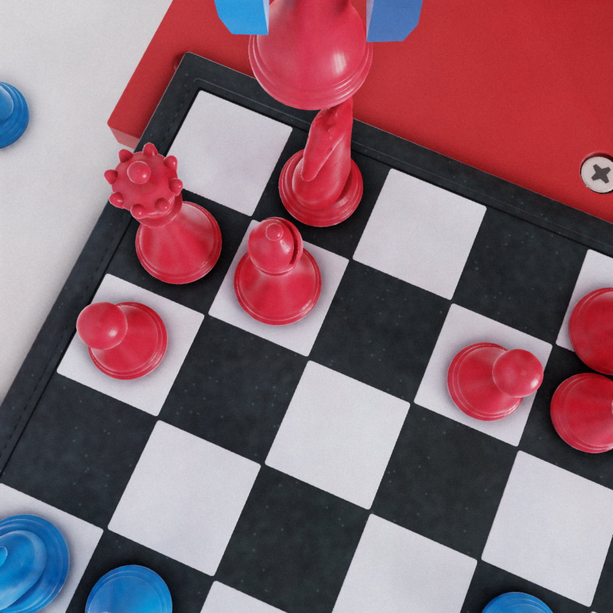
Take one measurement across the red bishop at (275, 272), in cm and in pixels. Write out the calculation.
Real size: about 1.7 cm
Opposite edges: (235, 296), (310, 253)
Size in the image = sqrt((310 - 235)^2 + (296 - 253)^2) = 86 px
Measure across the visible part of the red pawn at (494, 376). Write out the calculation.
Real size: about 1.4 cm
Opposite edges: (485, 420), (501, 346)
Size in the image = sqrt((501 - 485)^2 + (420 - 346)^2) = 76 px
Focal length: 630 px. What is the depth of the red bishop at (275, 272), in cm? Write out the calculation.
Distance from the camera = focal length * real size / size in the image = 630 * 1.7 / 86 = 12.5 cm
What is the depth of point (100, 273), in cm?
12.4
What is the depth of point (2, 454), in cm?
11.6
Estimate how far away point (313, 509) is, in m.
0.116
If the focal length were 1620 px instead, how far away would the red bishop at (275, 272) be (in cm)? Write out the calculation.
Distance from the camera = focal length * real size / size in the image = 1620 * 1.7 / 86 = 32.0 cm
